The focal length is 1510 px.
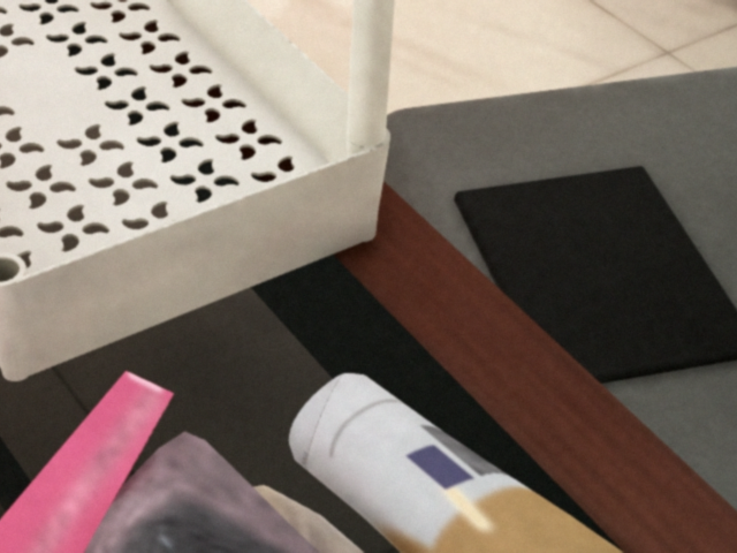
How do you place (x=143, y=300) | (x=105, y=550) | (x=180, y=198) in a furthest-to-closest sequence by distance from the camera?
(x=180, y=198)
(x=143, y=300)
(x=105, y=550)

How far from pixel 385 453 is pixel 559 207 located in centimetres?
56.6

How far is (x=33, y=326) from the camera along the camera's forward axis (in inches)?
23.23

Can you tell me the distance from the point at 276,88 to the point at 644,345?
0.369m

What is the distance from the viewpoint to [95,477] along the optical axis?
450 millimetres

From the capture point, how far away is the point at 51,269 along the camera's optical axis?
57.4cm

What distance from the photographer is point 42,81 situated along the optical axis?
73.3cm

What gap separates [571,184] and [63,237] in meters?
0.533

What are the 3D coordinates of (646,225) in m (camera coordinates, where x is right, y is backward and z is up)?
(0.197, -1.071, 0.036)

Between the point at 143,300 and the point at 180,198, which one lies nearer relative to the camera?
the point at 143,300

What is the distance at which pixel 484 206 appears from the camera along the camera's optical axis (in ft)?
3.534

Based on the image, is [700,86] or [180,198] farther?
[700,86]

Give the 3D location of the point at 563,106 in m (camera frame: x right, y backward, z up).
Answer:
(0.153, -1.185, 0.133)

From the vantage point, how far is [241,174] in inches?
27.03

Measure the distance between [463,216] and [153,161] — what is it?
1.376ft

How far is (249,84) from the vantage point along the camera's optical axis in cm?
73.9

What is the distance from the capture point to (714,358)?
3.209ft
